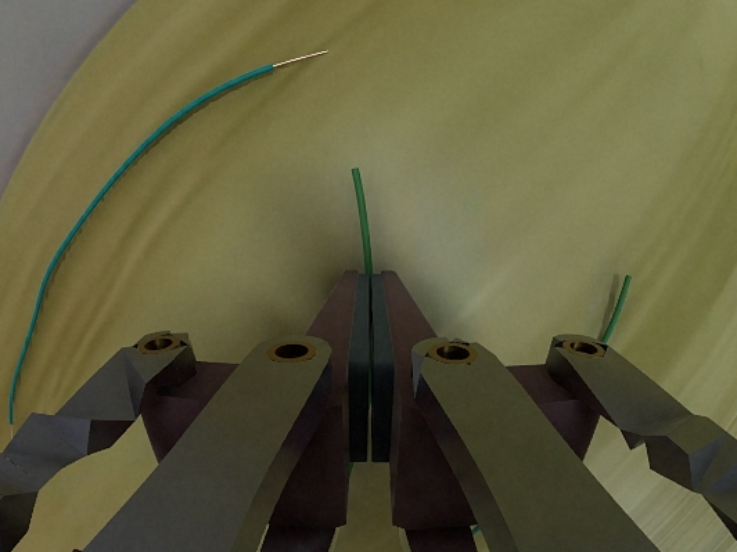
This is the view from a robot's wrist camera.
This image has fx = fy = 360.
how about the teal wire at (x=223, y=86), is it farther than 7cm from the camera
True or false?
True.
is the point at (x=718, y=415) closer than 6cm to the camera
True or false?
False.
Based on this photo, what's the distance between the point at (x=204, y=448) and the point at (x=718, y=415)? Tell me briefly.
Somewhere around 22.7cm.
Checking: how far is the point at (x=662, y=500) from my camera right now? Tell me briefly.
Looks like 12.0cm.
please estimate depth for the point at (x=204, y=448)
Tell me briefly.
Estimated at 2.3cm.
